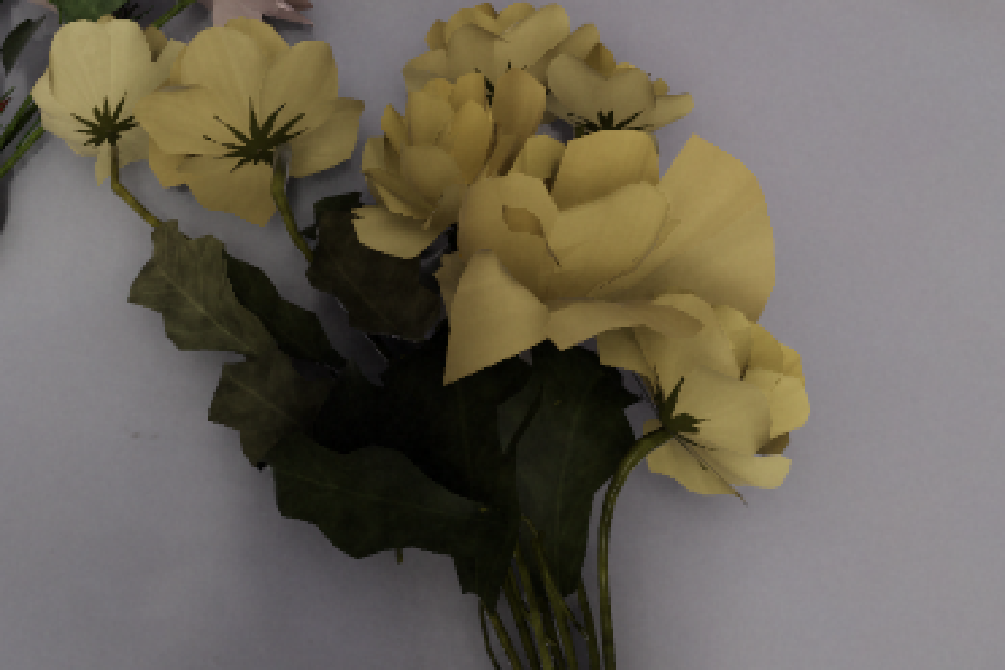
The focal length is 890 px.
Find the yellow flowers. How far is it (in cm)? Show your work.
Location: (471, 155)
Edges: (308, 523), (772, 236)
Span in pixels = √((772 − 308)² + (523 − 236)²) = 546 px
True span ≈ 12.6 cm
Distance = focal length × true span / span in pixels = 890 × 12.6 / 546 = 20.5 cm
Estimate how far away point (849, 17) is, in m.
0.326
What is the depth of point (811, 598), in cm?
21.5
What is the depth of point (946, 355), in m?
0.250
